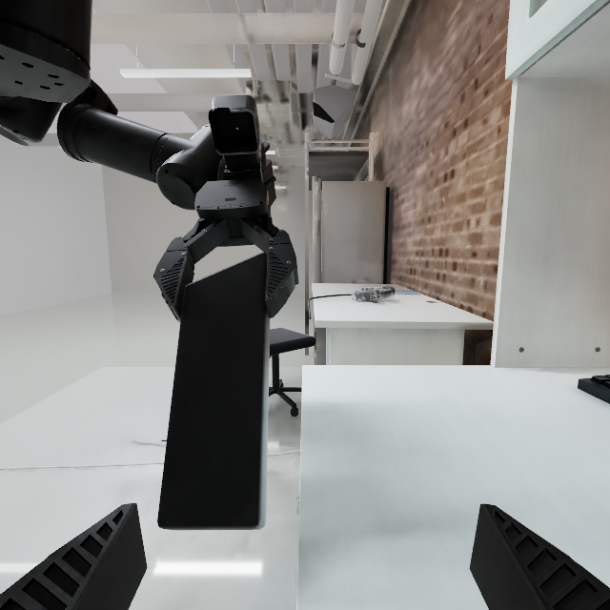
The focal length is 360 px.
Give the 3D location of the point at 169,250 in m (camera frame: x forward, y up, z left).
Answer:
(0.368, 0.057, 0.140)

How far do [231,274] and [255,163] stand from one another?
0.480 feet

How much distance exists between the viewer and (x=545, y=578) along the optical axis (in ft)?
0.295

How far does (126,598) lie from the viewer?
0.347 feet

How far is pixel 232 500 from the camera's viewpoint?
0.787ft

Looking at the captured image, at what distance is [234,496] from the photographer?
24.1cm

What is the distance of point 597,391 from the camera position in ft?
1.744

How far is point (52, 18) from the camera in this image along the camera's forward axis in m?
0.246

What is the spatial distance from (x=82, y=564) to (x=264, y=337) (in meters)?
0.221

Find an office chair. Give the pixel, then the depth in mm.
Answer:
(281, 344), 2081 mm

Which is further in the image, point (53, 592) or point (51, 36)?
point (51, 36)

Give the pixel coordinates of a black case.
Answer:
(228, 317)

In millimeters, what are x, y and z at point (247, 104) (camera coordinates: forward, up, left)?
(353, 199, 57)

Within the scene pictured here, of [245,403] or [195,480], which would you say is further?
[245,403]

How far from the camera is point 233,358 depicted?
29.8 cm

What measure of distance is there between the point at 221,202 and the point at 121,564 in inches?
13.56

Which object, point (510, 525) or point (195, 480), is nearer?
point (510, 525)

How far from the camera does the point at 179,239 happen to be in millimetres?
378

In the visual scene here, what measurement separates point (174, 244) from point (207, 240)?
0.034m
